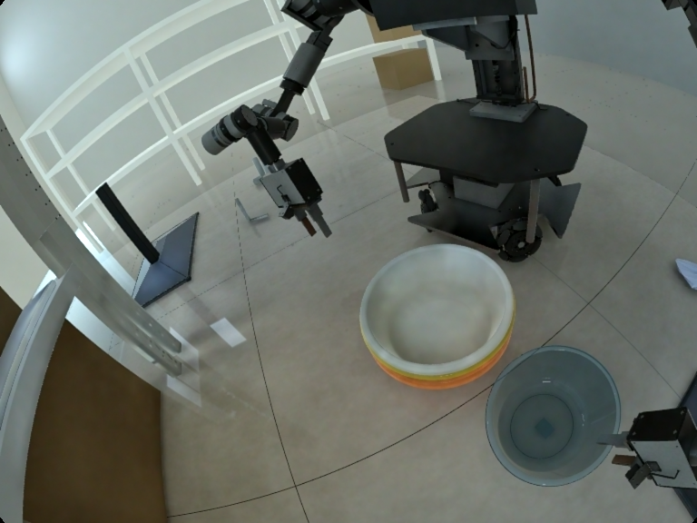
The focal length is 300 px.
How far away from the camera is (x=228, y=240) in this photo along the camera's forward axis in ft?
4.329

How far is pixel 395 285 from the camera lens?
649 mm

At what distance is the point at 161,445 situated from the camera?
2.074 ft

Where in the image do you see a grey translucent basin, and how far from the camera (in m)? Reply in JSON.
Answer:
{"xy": [558, 399], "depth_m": 0.451}

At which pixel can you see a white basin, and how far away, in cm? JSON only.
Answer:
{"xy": [427, 310], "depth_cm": 64.7}

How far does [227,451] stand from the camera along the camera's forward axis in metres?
0.590

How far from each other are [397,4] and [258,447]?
1.037 meters

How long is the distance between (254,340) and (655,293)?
3.796 ft

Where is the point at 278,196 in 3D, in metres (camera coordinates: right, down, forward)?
(-0.153, -0.141, 0.626)

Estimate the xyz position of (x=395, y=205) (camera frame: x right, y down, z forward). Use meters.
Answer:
(0.175, -0.209, 1.095)

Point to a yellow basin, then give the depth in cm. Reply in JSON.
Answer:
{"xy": [458, 373], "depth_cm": 43.2}

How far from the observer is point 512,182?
0.490m

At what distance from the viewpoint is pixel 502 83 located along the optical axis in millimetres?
664

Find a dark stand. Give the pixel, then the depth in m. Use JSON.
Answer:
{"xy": [163, 270], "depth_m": 1.244}

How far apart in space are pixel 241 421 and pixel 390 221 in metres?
0.792

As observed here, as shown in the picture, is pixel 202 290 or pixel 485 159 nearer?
pixel 485 159

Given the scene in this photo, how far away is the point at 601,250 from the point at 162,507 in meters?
1.401

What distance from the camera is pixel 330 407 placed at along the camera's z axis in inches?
24.38

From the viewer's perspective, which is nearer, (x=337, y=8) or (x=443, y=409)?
(x=443, y=409)

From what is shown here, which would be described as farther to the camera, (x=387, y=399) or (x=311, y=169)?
(x=311, y=169)

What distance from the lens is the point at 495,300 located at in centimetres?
53.7
